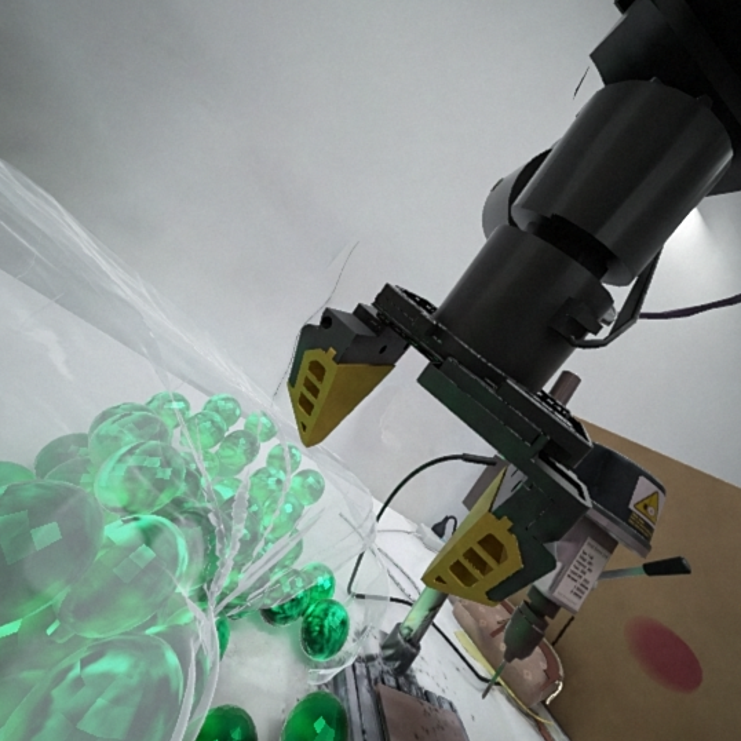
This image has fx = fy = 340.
**Question:** Is the green bauble at <327, 641>'s width under 90 millimetres?
**Answer:** Yes

**Question:** Along the viewing direction, how far away is the green bauble at <327, 641>? Write numbers in words.
**Answer:** Three hundred thirty-five millimetres

